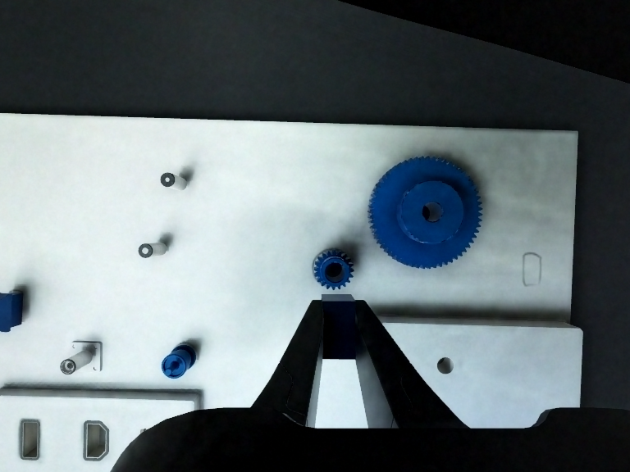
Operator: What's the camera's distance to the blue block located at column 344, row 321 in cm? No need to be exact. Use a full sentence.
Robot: Measured from the camera, the blue block located at column 344, row 321 is 13 cm away.
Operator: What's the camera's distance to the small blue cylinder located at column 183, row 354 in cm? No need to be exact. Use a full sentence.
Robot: Measured from the camera, the small blue cylinder located at column 183, row 354 is 20 cm away.
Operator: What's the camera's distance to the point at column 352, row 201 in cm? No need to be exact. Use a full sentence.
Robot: Measured from the camera, the point at column 352, row 201 is 21 cm away.
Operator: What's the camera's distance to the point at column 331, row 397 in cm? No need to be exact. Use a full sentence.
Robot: Measured from the camera, the point at column 331, row 397 is 20 cm away.
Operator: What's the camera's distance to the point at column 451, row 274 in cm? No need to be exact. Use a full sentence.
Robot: Measured from the camera, the point at column 451, row 274 is 21 cm away.
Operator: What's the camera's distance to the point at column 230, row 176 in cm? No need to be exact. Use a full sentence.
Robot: Measured from the camera, the point at column 230, row 176 is 21 cm away.
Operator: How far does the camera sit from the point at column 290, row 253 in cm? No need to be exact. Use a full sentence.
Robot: The camera is separated from the point at column 290, row 253 by 21 cm.
